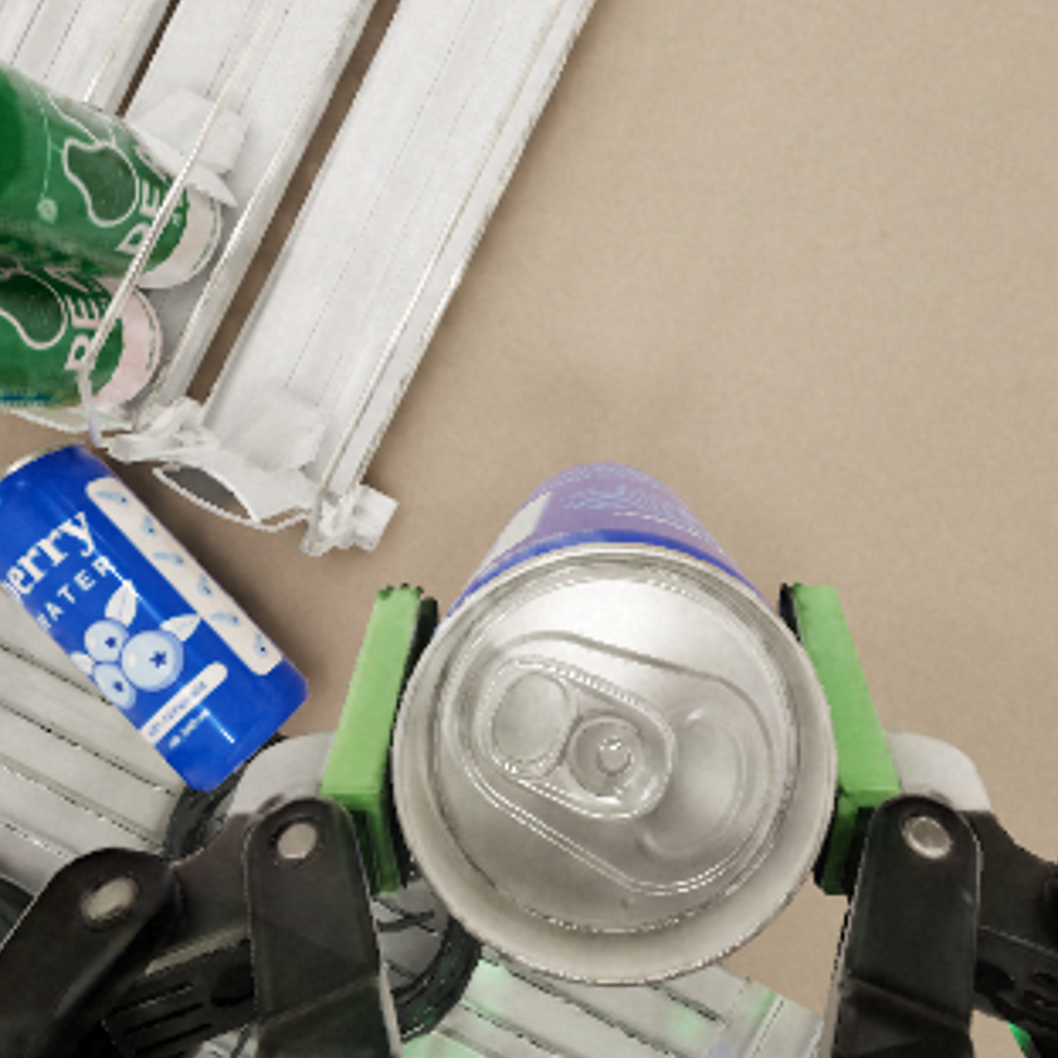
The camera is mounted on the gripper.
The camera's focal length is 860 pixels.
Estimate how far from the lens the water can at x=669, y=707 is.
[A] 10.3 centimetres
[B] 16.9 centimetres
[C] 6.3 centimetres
A
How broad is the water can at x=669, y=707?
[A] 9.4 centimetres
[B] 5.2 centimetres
B
